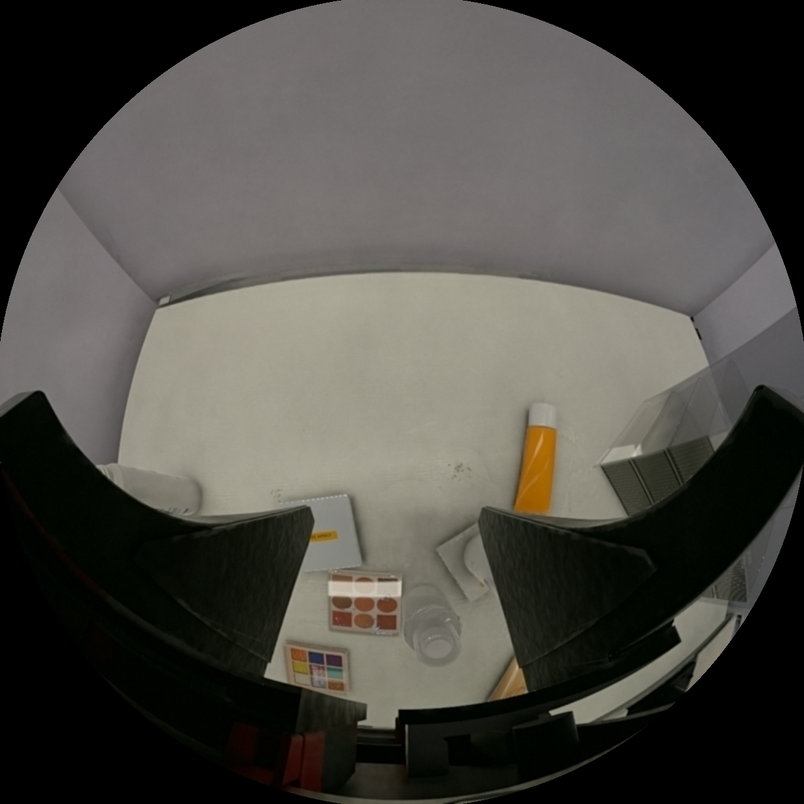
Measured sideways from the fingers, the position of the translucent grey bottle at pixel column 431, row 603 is 3 cm right.
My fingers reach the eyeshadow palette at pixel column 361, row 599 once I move 3 cm left, 18 cm down and 3 cm forward.
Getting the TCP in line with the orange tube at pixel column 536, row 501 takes 14 cm right and 12 cm down.
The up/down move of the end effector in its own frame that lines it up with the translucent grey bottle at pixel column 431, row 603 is 13 cm down.
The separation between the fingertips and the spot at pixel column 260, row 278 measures 41 cm.
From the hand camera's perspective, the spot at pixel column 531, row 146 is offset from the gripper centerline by 24 cm up.
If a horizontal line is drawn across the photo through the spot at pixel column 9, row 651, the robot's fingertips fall above it.
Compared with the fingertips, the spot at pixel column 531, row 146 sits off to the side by 14 cm right.
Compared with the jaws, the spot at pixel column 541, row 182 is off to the right.
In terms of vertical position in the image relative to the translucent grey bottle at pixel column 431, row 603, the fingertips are further up.
